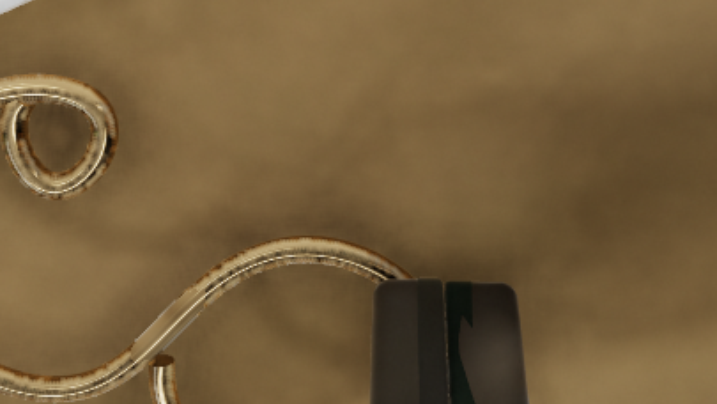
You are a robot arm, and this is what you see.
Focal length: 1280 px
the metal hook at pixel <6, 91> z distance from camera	129 mm
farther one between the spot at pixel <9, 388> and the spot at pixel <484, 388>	the spot at pixel <9, 388>
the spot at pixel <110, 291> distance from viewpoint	156 mm
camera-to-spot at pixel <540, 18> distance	140 mm
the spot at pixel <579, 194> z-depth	148 mm
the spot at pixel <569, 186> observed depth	147 mm
